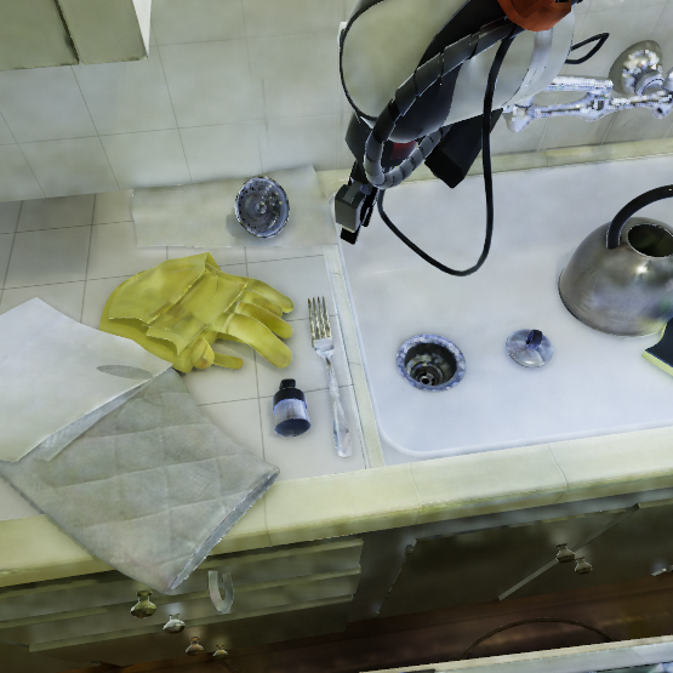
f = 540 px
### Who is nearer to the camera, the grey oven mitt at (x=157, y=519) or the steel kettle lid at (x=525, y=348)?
grey oven mitt

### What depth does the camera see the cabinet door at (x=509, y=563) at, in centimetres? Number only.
89.6

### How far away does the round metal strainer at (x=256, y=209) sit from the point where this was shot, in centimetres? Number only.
77.3

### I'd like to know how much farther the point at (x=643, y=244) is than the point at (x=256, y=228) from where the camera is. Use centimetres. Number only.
19.5

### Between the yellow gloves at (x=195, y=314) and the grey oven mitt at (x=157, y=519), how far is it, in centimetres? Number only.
24.7

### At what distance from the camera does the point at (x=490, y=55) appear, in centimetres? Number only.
37.9

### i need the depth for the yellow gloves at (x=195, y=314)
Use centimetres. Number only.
64.7

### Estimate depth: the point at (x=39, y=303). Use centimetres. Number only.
70.8

